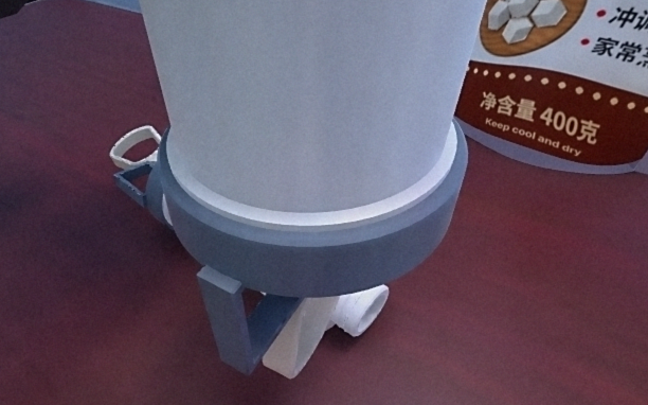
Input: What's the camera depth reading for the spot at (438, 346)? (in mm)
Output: Approx. 191 millimeters.
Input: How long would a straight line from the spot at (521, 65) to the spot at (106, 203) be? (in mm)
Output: Approx. 259 millimeters.
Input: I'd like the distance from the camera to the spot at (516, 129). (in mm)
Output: Approx. 286 millimeters.
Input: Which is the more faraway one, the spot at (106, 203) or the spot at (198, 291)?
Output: The spot at (106, 203).
